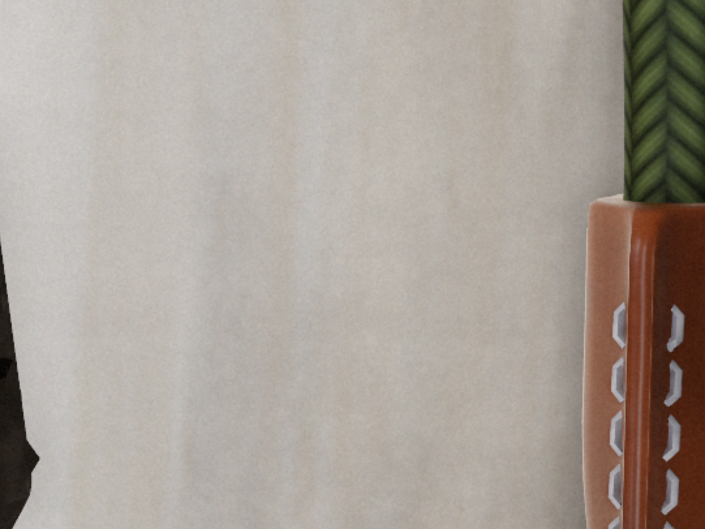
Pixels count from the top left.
Judging from the image, how far is the spot at pixel <187, 368> from the keychain at pixel <661, 434>?
1: 4.5 cm
2: 9.7 cm
3: 1.0 cm
4: 2.1 cm
1
What's the distance to the keychain at pixel <661, 434> from the camera position?
1: 24.3 cm
2: 8.7 cm
3: 14.5 cm
2
What's the z-distance of the spot at pixel <497, 527> from the camera?
1: 22.2 cm
2: 42.5 cm
3: 6.1 cm
4: 11.6 cm
4
Give me the direct distance from the spot at pixel <398, 231> to the spot at pixel <373, 369>.
1.2 cm
Compute the norm of the vector from the spot at pixel <497, 527> to the spot at pixel <662, 374>.
1: 1.8 cm
2: 3.4 cm
2
Say how far the spot at pixel <637, 73> is from the spot at pixel <544, 400>.
1: 5.9 cm
2: 2.1 cm
3: 3.5 cm
3
